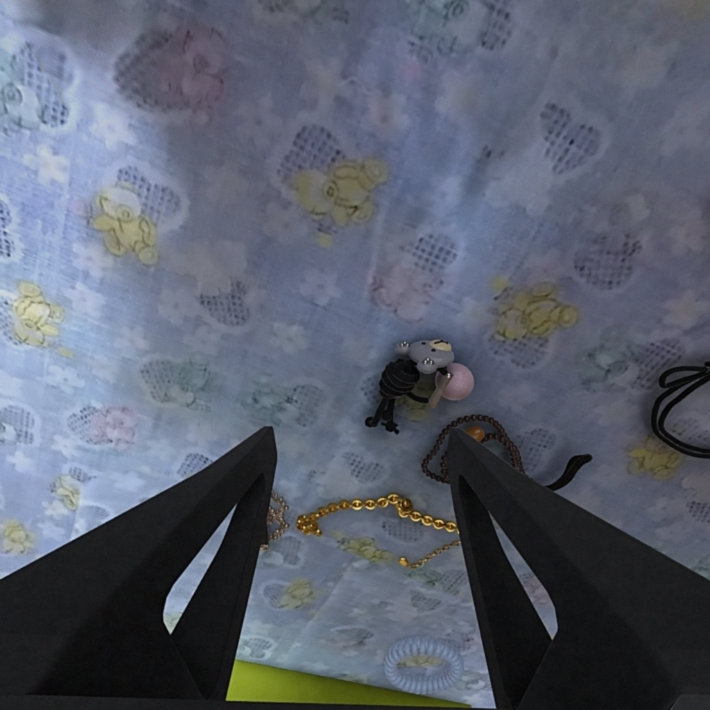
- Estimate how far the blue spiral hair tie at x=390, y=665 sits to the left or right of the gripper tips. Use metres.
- Right 0.020 metres.
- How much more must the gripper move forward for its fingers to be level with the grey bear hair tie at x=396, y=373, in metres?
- 0.031 metres.
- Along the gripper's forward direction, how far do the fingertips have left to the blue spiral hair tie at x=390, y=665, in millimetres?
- 17 millimetres.
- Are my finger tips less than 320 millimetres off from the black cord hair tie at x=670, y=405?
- Yes.
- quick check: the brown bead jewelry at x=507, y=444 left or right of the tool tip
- Right.
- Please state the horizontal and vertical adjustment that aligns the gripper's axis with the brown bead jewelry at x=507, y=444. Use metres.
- Right 0.068 metres, then down 0.033 metres.
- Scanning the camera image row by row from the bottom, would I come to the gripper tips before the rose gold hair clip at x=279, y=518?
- No.
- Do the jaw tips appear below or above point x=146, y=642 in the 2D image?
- Above.
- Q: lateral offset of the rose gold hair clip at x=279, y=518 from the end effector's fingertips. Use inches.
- Left 1.8 inches.
